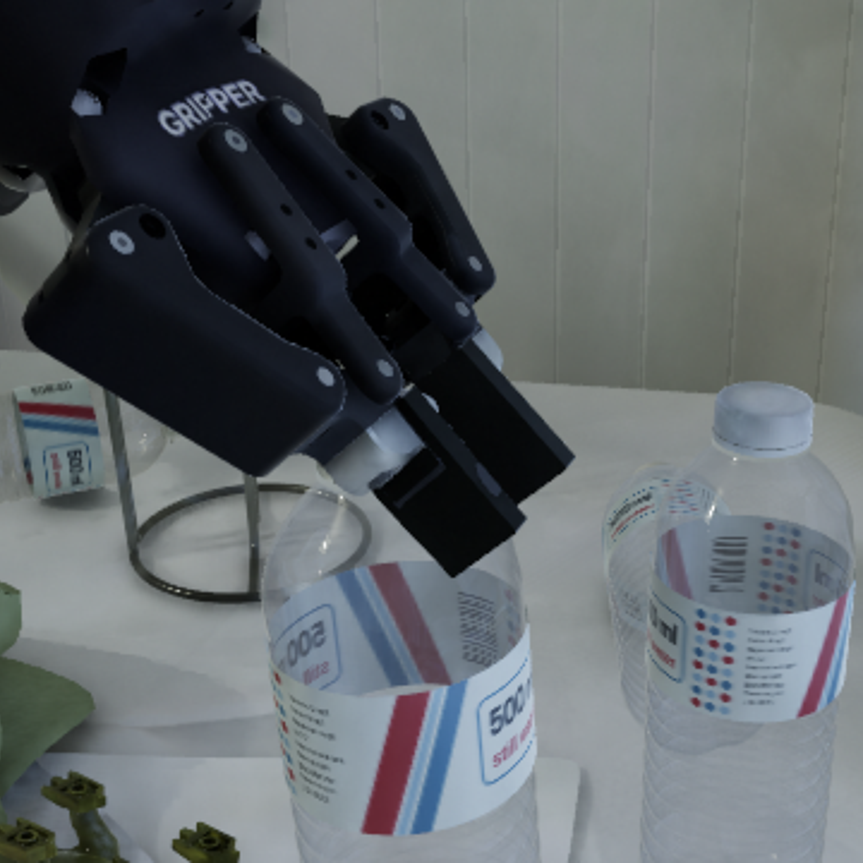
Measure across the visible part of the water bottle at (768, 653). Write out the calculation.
Real span ≈ 6.3 cm
Opposite edges: (645, 649), (846, 656)
Apparent span = √((846 − 645)² + (656 − 649)²) = 201 px
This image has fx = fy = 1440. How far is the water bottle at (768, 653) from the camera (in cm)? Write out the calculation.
Depth = focal length × real span ÷ apparent span = 1440 × 6.3 ÷ 201 = 45.1 cm
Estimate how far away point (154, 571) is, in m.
0.733
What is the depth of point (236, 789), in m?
0.568
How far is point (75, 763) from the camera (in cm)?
58.5
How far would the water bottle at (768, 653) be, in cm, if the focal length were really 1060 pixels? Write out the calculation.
Depth = focal length × real span ÷ apparent span = 1060 × 6.3 ÷ 201 = 33.2 cm
